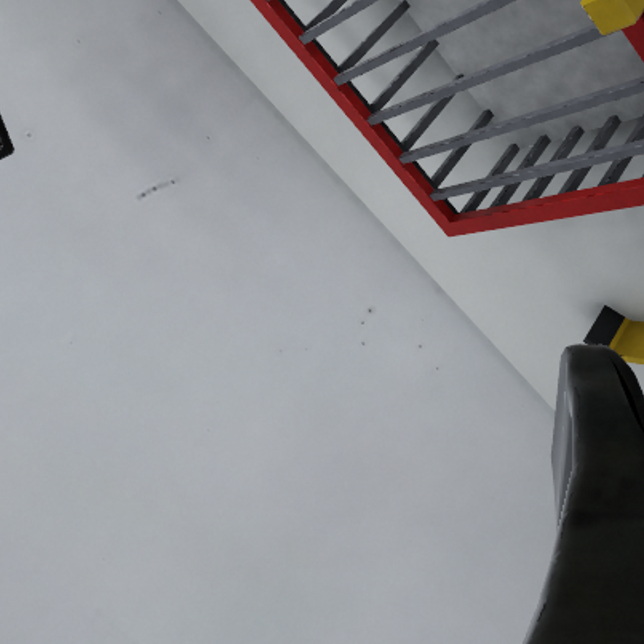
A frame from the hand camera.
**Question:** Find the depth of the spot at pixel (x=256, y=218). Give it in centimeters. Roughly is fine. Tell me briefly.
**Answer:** Roughly 49 cm.

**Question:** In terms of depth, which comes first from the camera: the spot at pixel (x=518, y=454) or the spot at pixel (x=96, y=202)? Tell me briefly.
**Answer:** Looks like the spot at pixel (x=96, y=202).

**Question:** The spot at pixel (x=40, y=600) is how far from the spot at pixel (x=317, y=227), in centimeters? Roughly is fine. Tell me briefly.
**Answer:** About 24 cm, straight-line.

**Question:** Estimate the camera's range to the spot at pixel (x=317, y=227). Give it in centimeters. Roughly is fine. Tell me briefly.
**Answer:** It's about 51 cm away.

